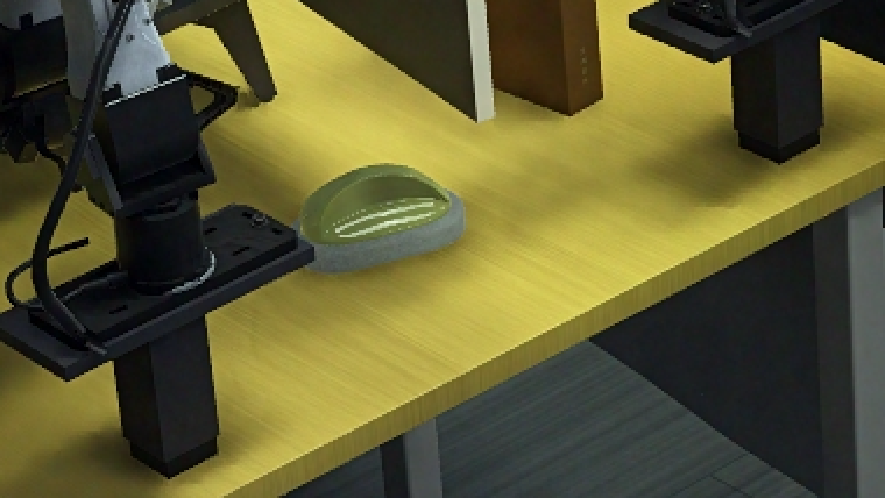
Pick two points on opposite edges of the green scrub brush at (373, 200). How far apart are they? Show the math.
Physical size ~ 7.5 cm
Opposite edges: (365, 167), (388, 260)
Apparent size = sqrt((388 - 365)**2 + (260 - 167)**2) = 96 px
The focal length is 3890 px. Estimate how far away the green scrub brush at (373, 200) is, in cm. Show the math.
Depth = focal length * physical size / apparent size = 3890 * 7.5 / 96 = 303.9 cm
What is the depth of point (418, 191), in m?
3.06
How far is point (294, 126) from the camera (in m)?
3.27
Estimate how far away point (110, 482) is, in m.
2.81
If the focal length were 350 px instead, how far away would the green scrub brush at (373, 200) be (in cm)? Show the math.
Depth = focal length * physical size / apparent size = 350 * 7.5 / 96 = 27.3 cm
